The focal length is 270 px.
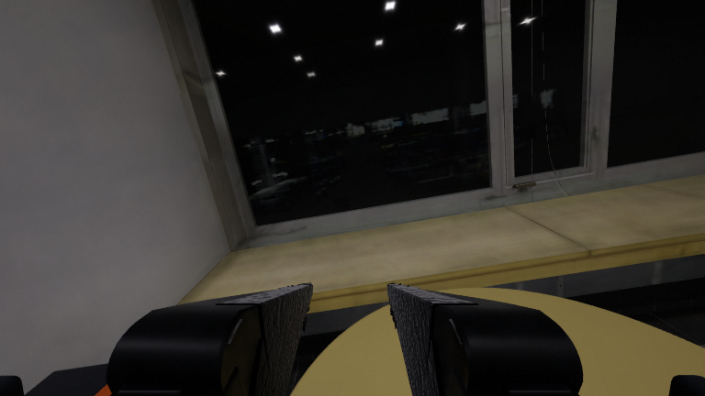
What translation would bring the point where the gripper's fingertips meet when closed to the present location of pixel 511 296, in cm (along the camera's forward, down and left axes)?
(69.9, 26.5, -50.0)

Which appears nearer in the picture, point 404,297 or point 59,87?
point 404,297

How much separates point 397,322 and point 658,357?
0.848 meters

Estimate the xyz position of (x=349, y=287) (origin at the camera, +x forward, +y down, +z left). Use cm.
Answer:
(103.4, 34.8, 1.3)

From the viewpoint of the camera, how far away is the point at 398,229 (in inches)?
59.16

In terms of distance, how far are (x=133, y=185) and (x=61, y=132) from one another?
26.8 cm

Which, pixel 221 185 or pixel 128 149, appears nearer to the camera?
pixel 128 149

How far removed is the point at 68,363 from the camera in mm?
720

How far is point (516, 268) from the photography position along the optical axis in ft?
3.323

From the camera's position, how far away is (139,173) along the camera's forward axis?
1055 mm

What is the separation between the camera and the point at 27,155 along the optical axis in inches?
27.92

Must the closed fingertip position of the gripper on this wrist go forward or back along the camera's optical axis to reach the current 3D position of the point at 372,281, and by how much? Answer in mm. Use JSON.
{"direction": "forward", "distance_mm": 909}

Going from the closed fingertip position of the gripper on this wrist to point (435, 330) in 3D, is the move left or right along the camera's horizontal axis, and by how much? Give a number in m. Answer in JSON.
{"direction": "right", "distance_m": 0.020}

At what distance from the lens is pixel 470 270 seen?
1.016 meters

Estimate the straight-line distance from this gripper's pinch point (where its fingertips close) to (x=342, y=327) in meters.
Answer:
1.628

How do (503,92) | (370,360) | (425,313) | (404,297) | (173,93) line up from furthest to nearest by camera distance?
(503,92)
(173,93)
(370,360)
(404,297)
(425,313)

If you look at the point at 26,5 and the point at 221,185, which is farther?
the point at 221,185

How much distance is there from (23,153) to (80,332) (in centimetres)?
51.3

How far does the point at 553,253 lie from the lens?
3.328 feet

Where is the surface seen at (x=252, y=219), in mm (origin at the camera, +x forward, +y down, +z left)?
(1749, 142, 655)

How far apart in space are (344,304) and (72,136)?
3.507 feet

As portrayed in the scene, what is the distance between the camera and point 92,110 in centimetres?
90.7

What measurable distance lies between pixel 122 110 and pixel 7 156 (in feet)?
1.413

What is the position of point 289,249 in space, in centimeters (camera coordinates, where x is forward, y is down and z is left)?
(149.7, 29.2, 35.4)

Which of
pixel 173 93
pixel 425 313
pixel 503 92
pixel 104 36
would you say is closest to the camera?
pixel 425 313

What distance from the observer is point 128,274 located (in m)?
0.940

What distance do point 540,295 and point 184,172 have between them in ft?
5.139
